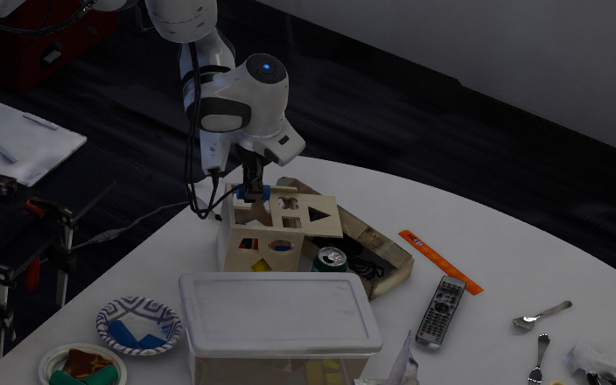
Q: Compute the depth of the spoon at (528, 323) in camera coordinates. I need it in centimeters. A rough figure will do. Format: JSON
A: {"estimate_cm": 291}
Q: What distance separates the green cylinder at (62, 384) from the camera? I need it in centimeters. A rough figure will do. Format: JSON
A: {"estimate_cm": 253}
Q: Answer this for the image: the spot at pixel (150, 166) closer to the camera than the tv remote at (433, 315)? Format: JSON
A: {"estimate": false}
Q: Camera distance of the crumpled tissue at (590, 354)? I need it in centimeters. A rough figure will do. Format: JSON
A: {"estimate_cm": 282}
